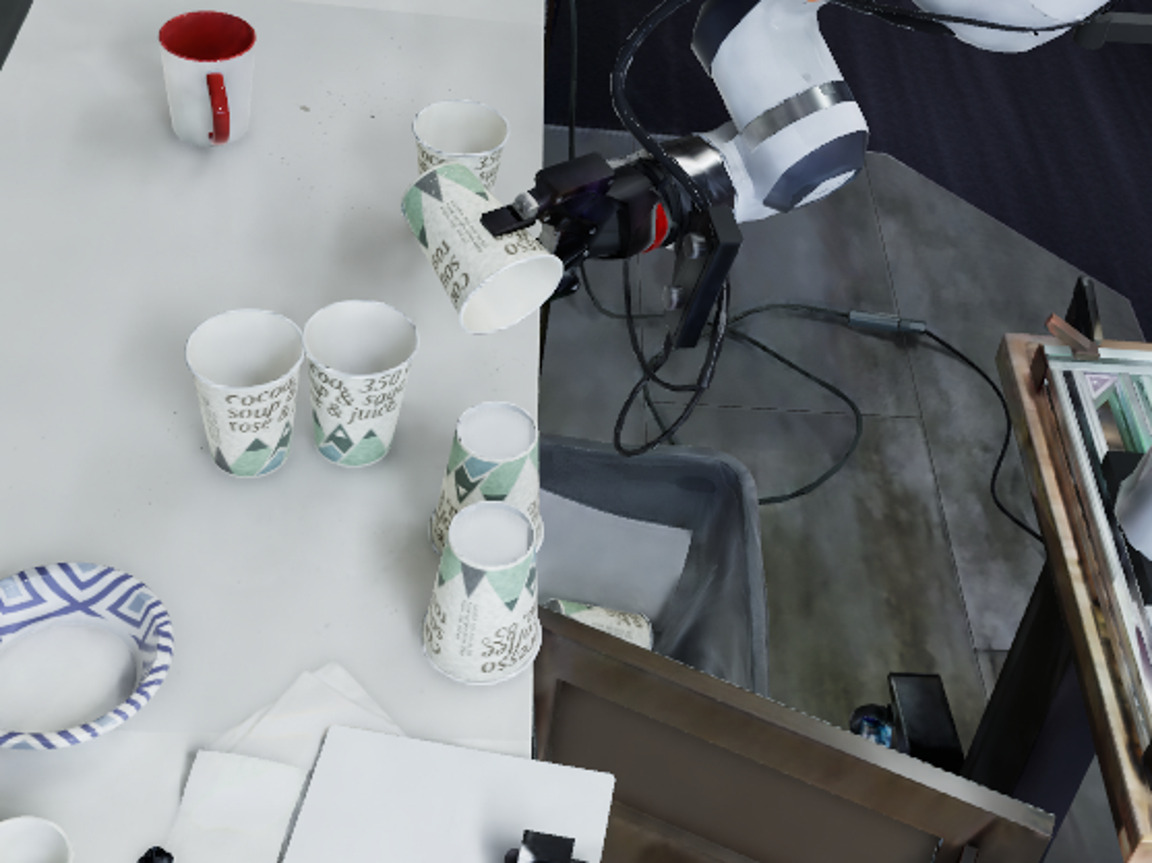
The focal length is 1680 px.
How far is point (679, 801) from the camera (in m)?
1.393
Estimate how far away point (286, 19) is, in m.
1.839
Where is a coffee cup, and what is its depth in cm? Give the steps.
Pixel: (367, 381)
Opposite edges: (360, 300), (360, 467)
Apparent span = 467 − 300 = 167 px
Real span ≈ 13.5 cm
Distance = focal length × real span ÷ apparent span = 1680 × 13.5 ÷ 167 = 135.8 cm
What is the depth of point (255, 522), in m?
1.291
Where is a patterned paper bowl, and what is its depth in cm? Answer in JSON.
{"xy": [34, 644], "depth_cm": 117.3}
